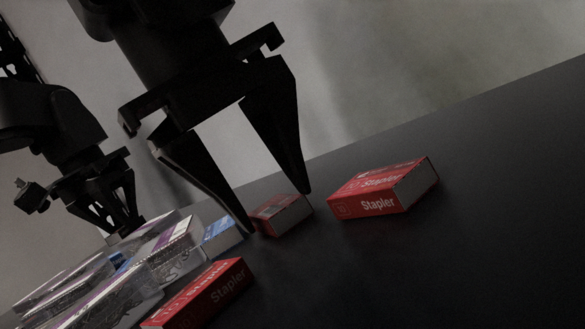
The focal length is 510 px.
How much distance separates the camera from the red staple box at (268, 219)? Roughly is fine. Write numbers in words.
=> twenty-nine centimetres
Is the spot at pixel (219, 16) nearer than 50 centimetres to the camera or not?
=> yep
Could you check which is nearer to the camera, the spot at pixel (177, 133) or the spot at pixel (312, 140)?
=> the spot at pixel (177, 133)
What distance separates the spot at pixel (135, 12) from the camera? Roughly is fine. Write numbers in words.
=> twenty-eight centimetres
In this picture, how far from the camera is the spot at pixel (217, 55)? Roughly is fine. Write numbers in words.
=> twenty-eight centimetres
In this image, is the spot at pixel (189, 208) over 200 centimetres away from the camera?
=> nope
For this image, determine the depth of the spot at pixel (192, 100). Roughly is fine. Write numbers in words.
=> twenty-eight centimetres
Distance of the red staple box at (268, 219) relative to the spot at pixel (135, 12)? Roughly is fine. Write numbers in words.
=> fourteen centimetres
